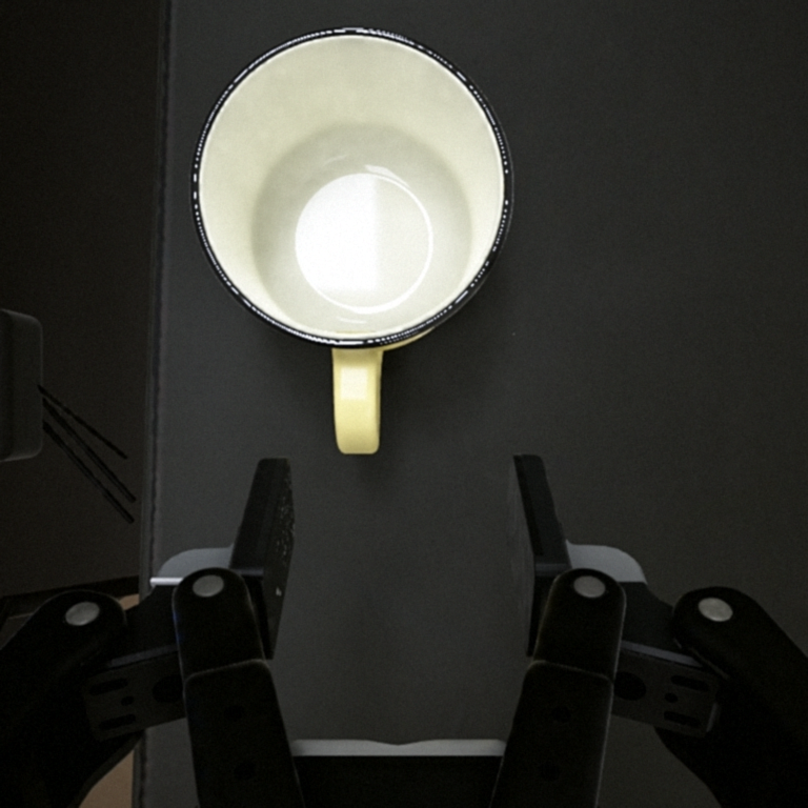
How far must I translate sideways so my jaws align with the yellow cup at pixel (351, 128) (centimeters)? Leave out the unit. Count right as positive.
-1.9
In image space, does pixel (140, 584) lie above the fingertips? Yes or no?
no
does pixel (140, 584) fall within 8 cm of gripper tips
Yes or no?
no
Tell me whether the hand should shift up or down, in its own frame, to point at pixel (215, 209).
up
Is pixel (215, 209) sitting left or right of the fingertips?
left
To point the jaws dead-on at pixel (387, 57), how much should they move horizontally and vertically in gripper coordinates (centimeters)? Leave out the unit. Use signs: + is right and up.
(-0.4, 7.1)
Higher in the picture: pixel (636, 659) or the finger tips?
the finger tips
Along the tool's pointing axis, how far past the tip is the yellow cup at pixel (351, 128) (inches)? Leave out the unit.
7.0
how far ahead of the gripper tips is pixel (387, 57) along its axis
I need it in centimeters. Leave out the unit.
12.5
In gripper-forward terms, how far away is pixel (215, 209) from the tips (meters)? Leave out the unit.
0.105
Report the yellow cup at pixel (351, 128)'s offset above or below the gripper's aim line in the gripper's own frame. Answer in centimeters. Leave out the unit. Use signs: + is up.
3.9
